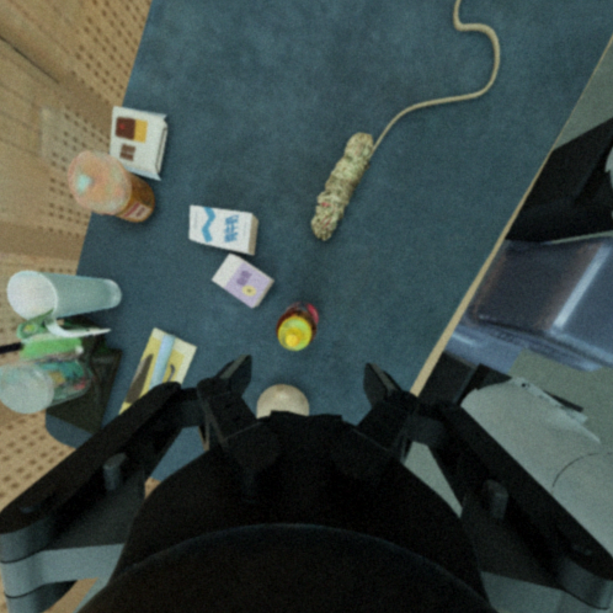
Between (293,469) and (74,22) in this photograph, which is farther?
(74,22)

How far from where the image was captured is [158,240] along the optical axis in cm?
37.5

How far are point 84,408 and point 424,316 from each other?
0.749 m

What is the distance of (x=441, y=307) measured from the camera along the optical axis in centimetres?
37.1

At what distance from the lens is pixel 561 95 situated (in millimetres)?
318

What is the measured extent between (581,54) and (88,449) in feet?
2.420

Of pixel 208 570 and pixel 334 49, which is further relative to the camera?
pixel 334 49

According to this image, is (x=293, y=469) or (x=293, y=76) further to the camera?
(x=293, y=76)

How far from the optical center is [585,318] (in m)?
0.335

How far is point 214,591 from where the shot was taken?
1.9 cm

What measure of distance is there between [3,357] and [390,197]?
0.944m

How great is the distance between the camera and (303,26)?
320mm

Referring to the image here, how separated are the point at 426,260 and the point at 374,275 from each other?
101 mm

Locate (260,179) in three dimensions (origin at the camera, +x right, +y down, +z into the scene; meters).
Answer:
(-0.085, -0.237, 0.353)

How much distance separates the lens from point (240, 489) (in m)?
0.049

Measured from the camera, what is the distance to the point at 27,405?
34.6 centimetres

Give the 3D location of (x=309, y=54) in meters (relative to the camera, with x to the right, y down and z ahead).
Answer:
(0.006, -0.430, 0.325)
